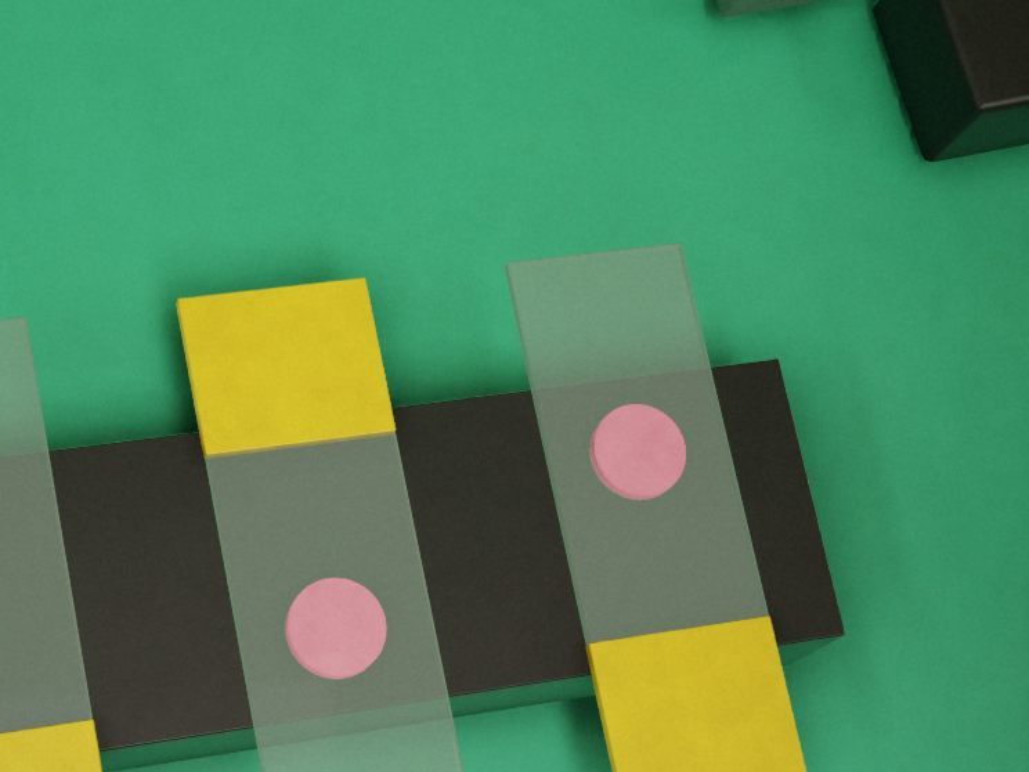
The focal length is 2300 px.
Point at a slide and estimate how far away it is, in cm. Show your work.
Pixel: (361, 684)
Opposite edges: (226, 583), (418, 548)
Size in the image = sqrt((418 - 226)^2 + (583 - 548)^2) = 195 px
Physical size: about 2.6 cm
Depth = focal length * physical size / size in the image = 2300 * 2.6 / 195 = 30.7 cm
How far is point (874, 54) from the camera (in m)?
0.36
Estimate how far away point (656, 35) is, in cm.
35.4
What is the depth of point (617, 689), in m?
0.30
